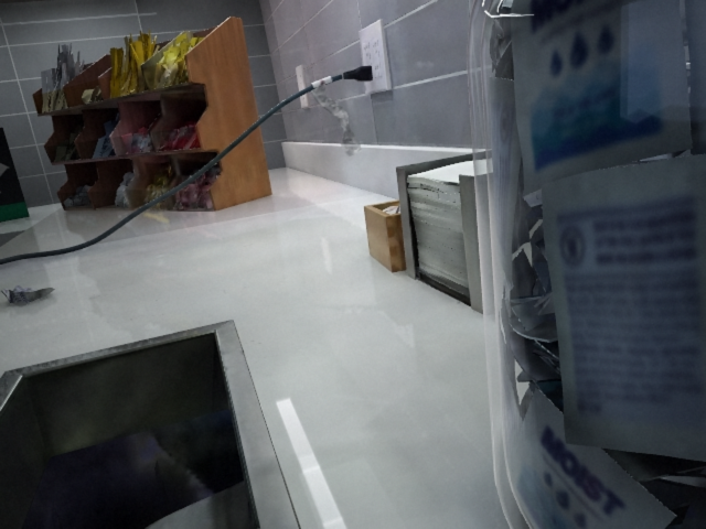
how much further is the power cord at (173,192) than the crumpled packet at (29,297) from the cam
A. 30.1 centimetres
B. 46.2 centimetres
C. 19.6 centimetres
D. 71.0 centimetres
A
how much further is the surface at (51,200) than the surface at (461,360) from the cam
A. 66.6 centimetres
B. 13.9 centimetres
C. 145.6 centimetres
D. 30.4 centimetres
C
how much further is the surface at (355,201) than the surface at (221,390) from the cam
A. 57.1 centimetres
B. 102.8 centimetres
A
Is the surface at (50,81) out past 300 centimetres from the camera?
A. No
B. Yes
A
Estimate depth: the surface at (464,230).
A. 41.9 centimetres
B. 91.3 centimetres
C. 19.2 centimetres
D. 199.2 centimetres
A
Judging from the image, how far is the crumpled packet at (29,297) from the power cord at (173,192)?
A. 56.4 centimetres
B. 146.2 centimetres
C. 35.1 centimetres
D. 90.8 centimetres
C
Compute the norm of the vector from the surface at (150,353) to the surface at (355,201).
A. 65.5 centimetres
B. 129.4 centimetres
A
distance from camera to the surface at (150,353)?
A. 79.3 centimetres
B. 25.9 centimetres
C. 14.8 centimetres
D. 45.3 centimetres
D
